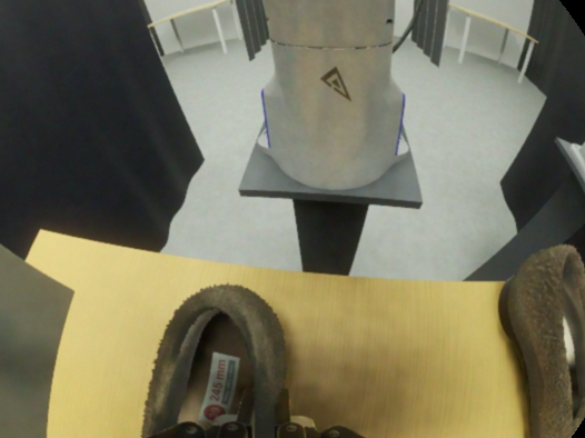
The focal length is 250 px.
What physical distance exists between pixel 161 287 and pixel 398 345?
0.745ft

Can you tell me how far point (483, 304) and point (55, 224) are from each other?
38.77 inches

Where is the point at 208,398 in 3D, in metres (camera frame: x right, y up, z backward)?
(-0.056, -0.123, -0.132)

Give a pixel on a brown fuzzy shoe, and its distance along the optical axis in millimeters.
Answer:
(543, 290), 116 millimeters

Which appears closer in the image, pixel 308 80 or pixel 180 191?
pixel 308 80

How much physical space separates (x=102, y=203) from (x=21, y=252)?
37.9cm

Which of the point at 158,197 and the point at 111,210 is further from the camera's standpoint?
the point at 158,197

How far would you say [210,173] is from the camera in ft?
4.531

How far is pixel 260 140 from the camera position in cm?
29.8

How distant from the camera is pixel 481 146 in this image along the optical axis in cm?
135.9

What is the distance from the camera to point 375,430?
0.135 m

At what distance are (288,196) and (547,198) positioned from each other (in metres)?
1.302

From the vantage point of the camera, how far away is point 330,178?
24.5cm

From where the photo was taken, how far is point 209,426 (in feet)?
0.400

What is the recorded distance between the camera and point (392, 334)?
0.180 m

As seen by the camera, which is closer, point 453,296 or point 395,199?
point 453,296

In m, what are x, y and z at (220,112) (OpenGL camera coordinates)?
(-0.553, 0.839, -1.779)

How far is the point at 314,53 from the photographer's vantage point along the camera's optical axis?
155 mm
